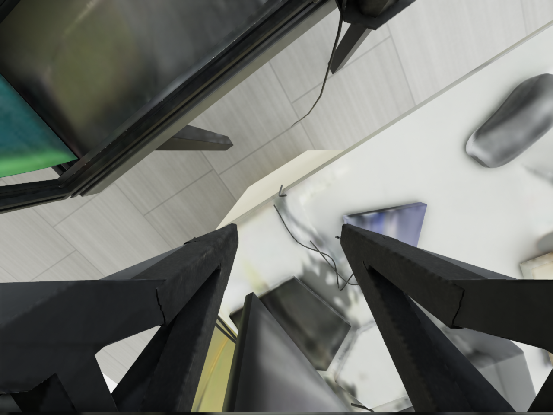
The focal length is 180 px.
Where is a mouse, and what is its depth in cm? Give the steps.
Location: (518, 111)
Endpoints: (500, 105), (538, 140)
Span in pixels = √((538 - 500)² + (140 - 105)²) = 52 px
True span ≈ 5.7 cm
Depth = focal length · true span / span in pixels = 180 · 5.7 / 52 = 19.7 cm
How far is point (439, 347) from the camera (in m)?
0.057
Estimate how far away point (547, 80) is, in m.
0.195
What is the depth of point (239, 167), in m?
0.954
